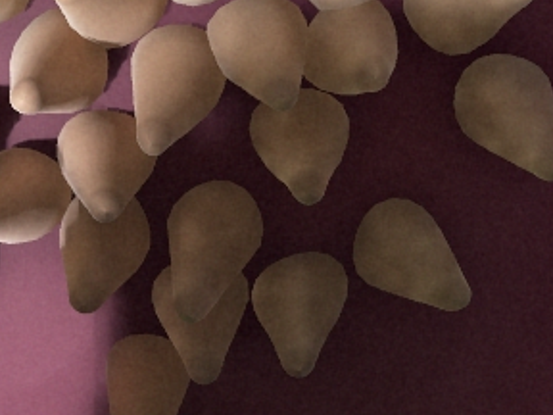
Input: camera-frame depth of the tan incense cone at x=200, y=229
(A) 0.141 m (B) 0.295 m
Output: (A) 0.141 m
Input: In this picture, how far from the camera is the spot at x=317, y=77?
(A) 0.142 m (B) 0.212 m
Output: (A) 0.142 m
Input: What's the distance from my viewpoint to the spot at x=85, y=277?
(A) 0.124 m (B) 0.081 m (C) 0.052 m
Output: (A) 0.124 m
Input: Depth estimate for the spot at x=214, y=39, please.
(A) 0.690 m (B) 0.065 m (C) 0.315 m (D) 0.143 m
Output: (D) 0.143 m
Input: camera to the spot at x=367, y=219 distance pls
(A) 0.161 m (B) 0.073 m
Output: (A) 0.161 m
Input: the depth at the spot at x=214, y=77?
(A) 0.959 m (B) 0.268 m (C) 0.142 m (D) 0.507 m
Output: (C) 0.142 m
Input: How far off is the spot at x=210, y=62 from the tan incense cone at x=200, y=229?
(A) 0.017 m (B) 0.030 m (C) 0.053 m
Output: (B) 0.030 m
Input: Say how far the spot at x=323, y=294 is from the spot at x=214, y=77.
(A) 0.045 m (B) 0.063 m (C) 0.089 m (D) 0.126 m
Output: (A) 0.045 m
